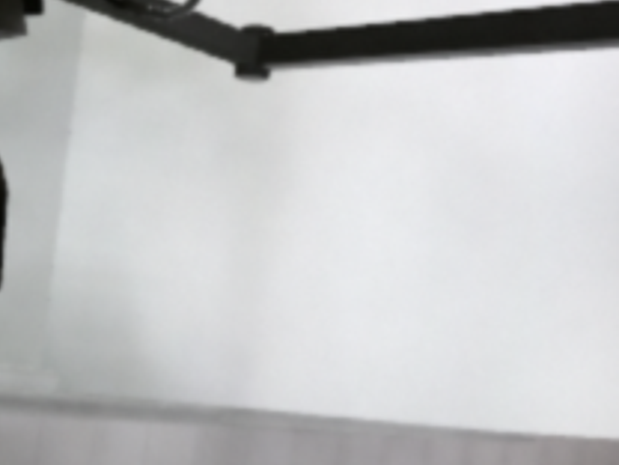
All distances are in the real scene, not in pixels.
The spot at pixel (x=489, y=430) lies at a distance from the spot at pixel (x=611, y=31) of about four hundred fourteen millimetres.
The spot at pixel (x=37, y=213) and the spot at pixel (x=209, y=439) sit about two hundred twenty-seven millimetres from each other.
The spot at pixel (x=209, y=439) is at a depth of six hundred sixty millimetres.
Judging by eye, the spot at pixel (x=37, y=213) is five hundred seventy-eight millimetres from the camera.
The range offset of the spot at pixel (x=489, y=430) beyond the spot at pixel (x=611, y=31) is three hundred three millimetres.
